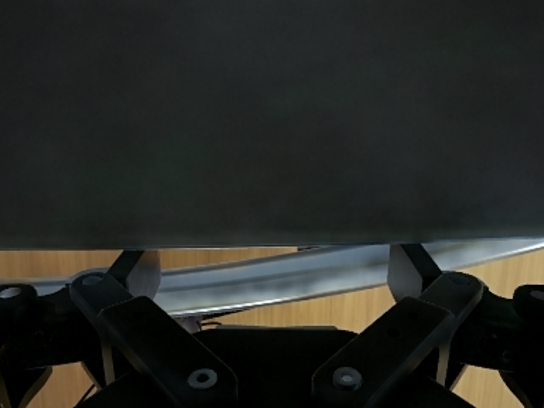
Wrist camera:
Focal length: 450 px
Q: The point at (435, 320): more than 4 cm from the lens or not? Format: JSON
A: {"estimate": true}
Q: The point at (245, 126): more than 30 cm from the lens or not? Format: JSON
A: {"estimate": false}
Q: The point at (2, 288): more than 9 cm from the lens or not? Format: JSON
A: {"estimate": true}
